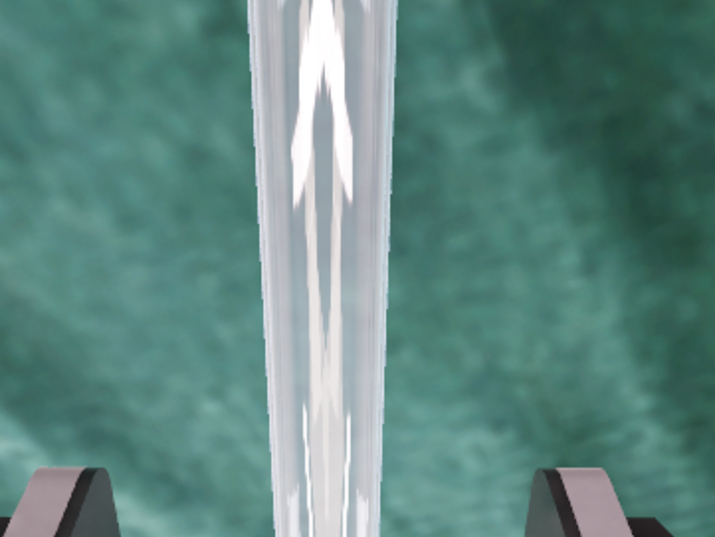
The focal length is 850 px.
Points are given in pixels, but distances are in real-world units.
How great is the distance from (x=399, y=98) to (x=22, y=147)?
5.7 centimetres

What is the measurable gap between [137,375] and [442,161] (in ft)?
0.214

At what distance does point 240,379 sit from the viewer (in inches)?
5.88

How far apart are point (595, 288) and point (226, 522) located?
0.276 ft

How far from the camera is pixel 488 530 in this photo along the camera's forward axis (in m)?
0.168

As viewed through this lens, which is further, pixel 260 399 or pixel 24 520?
pixel 260 399

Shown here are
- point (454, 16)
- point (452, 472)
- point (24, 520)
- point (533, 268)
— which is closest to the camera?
point (24, 520)

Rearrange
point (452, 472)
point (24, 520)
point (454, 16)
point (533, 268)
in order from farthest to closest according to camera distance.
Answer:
point (452, 472)
point (533, 268)
point (454, 16)
point (24, 520)

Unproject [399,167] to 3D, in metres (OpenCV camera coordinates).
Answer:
(0.006, -0.015, 0.130)

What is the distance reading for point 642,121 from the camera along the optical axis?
128 mm

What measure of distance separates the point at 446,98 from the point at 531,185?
0.063ft

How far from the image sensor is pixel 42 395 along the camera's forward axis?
14.9 centimetres

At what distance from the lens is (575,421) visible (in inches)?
6.11

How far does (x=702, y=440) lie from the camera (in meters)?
0.158

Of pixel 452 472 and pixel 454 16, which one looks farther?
pixel 452 472

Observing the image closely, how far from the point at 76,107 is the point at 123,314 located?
0.036 m

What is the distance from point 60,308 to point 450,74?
7.5 centimetres

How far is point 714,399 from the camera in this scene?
15.3 centimetres

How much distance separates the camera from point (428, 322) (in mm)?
144

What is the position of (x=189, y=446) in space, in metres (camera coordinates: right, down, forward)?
(-0.031, 0.033, 0.157)

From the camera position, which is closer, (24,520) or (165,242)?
(24,520)

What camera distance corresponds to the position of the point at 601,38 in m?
0.122

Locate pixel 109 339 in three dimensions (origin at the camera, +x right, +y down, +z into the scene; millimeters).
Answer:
(-43, 12, 145)
